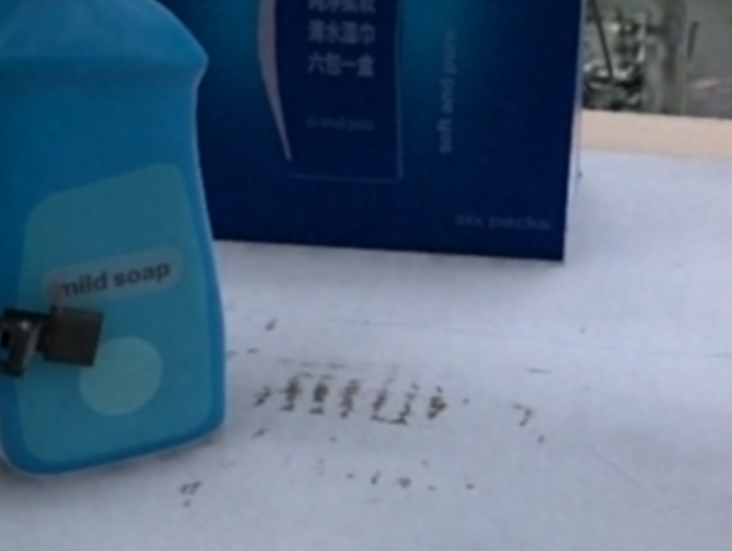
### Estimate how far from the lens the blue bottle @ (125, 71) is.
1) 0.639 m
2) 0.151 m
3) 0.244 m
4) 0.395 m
1

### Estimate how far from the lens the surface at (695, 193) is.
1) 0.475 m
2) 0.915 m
2

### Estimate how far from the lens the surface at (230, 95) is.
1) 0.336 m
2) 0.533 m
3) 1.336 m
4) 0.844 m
4

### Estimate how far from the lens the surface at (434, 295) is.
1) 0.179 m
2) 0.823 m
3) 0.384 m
2

